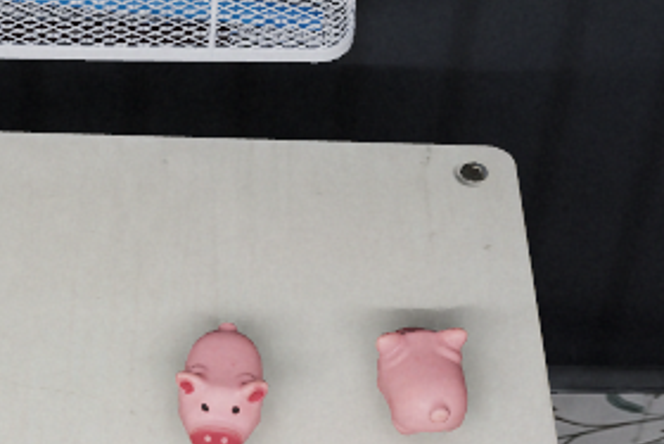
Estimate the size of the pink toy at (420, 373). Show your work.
Physical span: about 3.9 cm
Opposite edges: (420, 328), (420, 432)
Apparent span = 432 - 328 = 104 px
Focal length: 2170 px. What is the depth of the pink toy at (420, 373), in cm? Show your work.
Distance from the camera = focal length * physical span / apparent span = 2170 * 3.9 / 104 = 81.4 cm
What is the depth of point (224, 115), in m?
1.178
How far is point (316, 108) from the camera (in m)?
1.173
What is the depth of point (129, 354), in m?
0.830
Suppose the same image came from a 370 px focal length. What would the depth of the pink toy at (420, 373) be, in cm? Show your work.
Distance from the camera = focal length * physical span / apparent span = 370 * 3.9 / 104 = 13.9 cm
